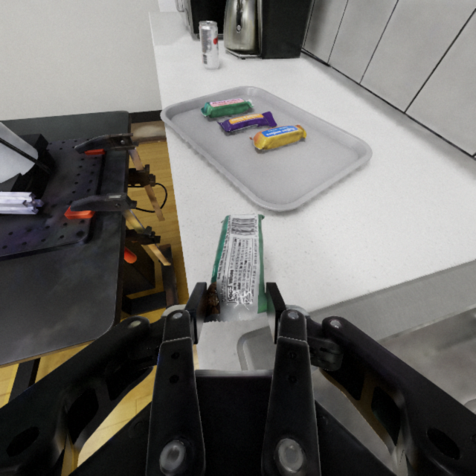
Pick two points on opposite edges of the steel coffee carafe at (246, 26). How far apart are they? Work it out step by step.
Physical size ≈ 12.6 cm
Opposite edges: (224, 26), (258, 26)
Size in the image = 258 - 224 = 34 px
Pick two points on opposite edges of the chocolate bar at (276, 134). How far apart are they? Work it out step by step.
Physical size ≈ 4.3 cm
Opposite edges: (275, 127), (280, 146)
Size in the image = √((280 - 275)² + (146 - 127)²) = 20 px
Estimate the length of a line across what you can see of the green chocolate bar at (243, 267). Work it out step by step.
Physical size ≈ 4.0 cm
Opposite edges: (212, 268), (263, 267)
Size in the image = √((263 - 212)² + (268 - 267)²) = 51 px
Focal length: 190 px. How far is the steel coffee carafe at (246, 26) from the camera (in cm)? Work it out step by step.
Depth = focal length · physical size / size in the image = 190 · 12.6 / 34 = 70.4 cm
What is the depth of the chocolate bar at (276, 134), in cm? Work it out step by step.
Depth = focal length · physical size / size in the image = 190 · 4.3 / 20 = 40.9 cm
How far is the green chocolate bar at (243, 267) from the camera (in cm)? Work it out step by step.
Depth = focal length · physical size / size in the image = 190 · 4.0 / 51 = 14.9 cm
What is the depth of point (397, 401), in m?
0.060
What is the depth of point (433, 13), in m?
0.421
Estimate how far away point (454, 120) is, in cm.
42.5
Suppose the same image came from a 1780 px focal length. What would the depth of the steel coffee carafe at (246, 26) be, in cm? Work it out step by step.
Depth = focal length · physical size / size in the image = 1780 · 12.6 / 34 = 659.6 cm
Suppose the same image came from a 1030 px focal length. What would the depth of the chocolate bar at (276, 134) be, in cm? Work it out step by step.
Depth = focal length · physical size / size in the image = 1030 · 4.3 / 20 = 221.4 cm
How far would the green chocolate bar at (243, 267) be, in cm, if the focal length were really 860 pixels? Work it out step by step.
Depth = focal length · physical size / size in the image = 860 · 4.0 / 51 = 67.5 cm
